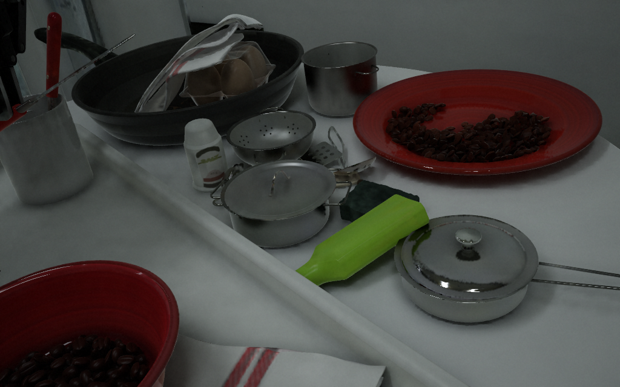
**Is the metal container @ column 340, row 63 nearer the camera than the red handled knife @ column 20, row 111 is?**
No

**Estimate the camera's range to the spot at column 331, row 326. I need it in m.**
Roughly 0.377 metres

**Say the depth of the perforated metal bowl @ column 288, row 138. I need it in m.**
Roughly 0.644 metres

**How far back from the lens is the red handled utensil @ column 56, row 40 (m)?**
Roughly 0.578 metres

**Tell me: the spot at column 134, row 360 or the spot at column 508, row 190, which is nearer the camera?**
The spot at column 134, row 360

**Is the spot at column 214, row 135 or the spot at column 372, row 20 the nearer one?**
The spot at column 214, row 135

